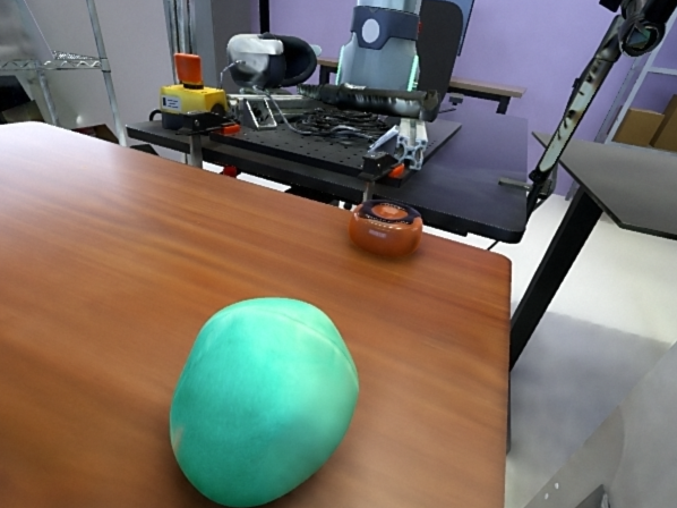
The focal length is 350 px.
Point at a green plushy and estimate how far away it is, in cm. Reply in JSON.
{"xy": [253, 437], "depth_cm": 9.5}
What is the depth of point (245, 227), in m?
0.288
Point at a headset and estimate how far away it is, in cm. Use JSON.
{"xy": [293, 68], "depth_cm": 77.4}
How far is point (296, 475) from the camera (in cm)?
10.9
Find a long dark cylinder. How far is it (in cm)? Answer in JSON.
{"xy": [390, 104], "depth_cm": 58.1}
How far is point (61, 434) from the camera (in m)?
0.134
